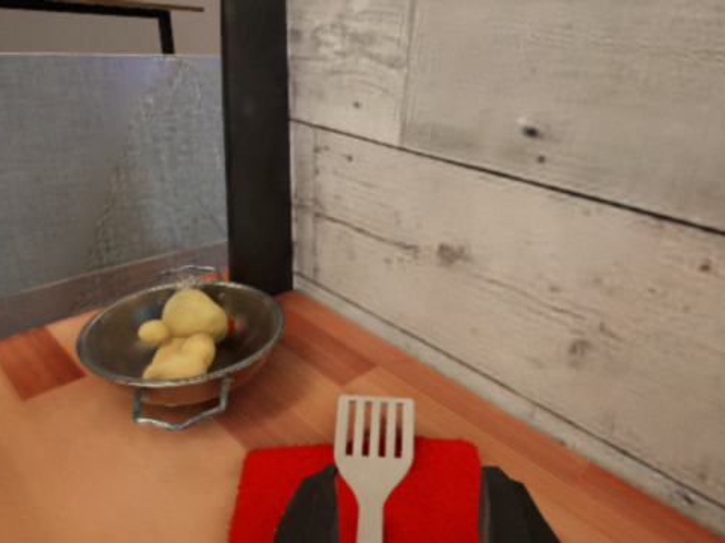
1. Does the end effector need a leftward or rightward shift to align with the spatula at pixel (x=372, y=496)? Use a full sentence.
From the hand's current position, the spatula at pixel (x=372, y=496) is to the left.
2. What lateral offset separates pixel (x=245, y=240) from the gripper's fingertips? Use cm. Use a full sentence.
The side offset from the fingertips to pixel (x=245, y=240) works out to 9.8 cm left.
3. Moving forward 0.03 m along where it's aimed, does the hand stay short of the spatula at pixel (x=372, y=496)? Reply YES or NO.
YES
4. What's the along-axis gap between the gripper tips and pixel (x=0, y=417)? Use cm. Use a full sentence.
The approach depth from the fingertips to pixel (x=0, y=417) is about 7.9 cm.
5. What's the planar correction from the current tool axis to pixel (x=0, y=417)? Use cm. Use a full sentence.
The in-plane displacement from the gripper axis to pixel (x=0, y=417) amounts to 18.4 cm left and 2.7 cm down.
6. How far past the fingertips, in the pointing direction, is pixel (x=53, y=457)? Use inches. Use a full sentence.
Along the gripper's pointing direction, pixel (x=53, y=457) lies ahead of the fingertips by 2.3 in.
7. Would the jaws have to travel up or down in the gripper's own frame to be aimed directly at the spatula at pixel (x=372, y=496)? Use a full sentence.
In the tool frame, pointing straight at the spatula at pixel (x=372, y=496) requires the gripper to move down.
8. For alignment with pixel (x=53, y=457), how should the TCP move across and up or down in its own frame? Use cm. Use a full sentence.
The in-plane displacement from the gripper axis to pixel (x=53, y=457) amounts to 14.7 cm left and 3.3 cm down.
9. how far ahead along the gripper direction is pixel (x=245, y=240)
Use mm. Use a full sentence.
Pixel (x=245, y=240) lies ahead of the gripper tips, along the gripper axis, by 186 mm.
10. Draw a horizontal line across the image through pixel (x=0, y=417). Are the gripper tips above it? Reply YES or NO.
NO.
